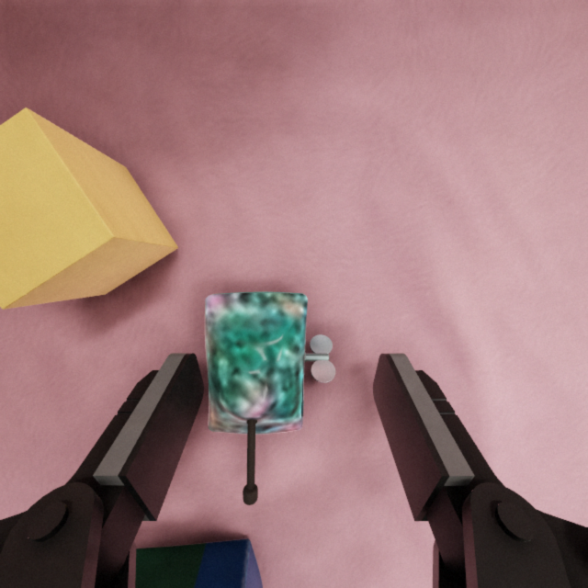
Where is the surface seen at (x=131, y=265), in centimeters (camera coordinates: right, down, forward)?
(-5.6, -1.0, 8.5)

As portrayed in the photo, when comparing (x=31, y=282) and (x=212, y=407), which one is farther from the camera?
(x=212, y=407)

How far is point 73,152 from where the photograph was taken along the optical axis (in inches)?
2.58

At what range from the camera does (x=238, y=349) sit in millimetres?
76

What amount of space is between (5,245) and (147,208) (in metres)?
0.04

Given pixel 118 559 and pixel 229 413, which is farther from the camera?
pixel 229 413

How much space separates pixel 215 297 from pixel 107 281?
3.9cm

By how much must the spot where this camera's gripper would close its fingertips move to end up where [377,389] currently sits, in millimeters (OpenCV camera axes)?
(31, 5, 1)

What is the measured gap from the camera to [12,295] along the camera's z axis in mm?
63

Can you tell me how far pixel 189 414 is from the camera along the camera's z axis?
0.08m

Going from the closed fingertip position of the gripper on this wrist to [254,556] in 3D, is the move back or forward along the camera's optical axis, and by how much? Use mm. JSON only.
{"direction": "forward", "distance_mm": 25}

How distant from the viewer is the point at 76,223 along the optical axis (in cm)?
6.1

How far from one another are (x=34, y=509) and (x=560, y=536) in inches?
3.70

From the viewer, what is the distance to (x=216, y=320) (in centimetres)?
7.9

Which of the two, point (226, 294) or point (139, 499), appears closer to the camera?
point (139, 499)

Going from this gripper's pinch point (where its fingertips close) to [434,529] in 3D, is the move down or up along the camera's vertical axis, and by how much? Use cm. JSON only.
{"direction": "down", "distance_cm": 2.4}

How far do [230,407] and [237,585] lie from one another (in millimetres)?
82

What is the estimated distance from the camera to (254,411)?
73 millimetres

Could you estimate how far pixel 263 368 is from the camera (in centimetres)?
7.4

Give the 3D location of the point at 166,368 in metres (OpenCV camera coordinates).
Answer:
(-0.038, 0.022, 0.073)

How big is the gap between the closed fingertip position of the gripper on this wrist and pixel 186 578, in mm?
96

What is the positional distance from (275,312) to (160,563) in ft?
0.40

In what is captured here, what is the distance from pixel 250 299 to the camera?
3.26 inches

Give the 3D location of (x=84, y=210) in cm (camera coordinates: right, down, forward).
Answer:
(-5.1, -2.0, 6.0)
